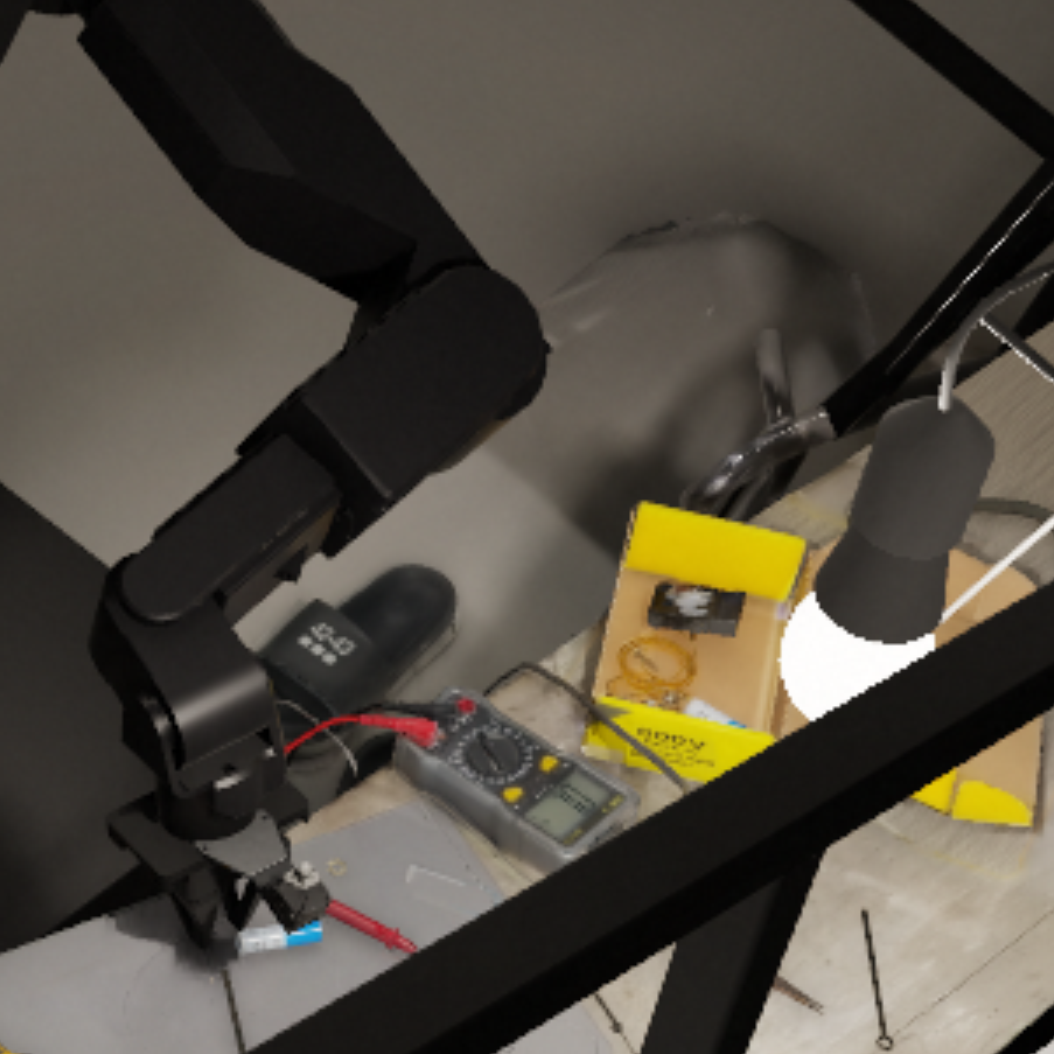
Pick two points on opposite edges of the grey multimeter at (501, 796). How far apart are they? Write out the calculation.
Physical size ≈ 7.0 cm
Edges: (476, 829), (545, 742)
Size in pixels = √((545 - 476)² + (829 - 742)²) = 111 px
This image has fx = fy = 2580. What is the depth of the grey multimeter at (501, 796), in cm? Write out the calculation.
Distance = focal length · physical size / size in pixels = 2580 · 7.0 / 111 = 162.7 cm
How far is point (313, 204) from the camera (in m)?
1.510
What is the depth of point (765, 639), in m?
1.710
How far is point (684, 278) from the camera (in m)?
2.783
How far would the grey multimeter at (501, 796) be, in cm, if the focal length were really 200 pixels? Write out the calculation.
Distance = focal length · physical size / size in pixels = 200 · 7.0 / 111 = 12.6 cm
